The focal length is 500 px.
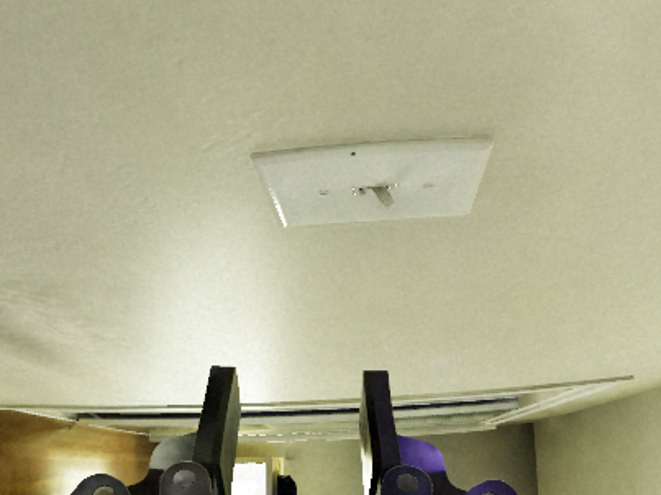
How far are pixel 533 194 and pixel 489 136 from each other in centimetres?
7.5

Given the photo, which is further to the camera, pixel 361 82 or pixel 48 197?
pixel 48 197

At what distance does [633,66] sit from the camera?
193 millimetres

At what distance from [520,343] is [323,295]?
38.5 cm

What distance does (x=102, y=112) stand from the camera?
0.700 ft

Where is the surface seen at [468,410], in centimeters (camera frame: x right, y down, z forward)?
(56.4, 64.6, 190.7)

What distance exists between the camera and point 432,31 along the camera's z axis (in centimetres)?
18.5

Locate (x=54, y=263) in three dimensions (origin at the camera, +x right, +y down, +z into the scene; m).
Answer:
(-0.219, 0.006, 0.361)

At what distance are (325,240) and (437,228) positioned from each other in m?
0.079

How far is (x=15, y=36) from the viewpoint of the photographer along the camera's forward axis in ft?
0.530

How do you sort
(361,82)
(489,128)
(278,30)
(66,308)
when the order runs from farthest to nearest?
(66,308), (489,128), (361,82), (278,30)

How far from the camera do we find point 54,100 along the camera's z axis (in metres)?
0.200

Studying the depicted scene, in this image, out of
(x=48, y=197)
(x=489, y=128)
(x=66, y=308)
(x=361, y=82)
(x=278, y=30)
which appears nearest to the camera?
(x=278, y=30)

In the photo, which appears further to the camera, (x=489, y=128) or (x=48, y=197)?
(x=48, y=197)

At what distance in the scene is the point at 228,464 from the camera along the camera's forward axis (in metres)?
0.125

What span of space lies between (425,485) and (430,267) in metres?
0.322

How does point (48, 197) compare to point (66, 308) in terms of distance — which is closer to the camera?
point (48, 197)

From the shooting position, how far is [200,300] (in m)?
0.468

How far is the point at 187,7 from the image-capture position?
0.167 m

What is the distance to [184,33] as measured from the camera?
0.178 meters

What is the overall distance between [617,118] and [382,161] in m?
0.127

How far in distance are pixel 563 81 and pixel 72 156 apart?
0.244 meters

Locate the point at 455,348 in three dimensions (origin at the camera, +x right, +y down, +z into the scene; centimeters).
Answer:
(18.4, 14.5, 71.4)
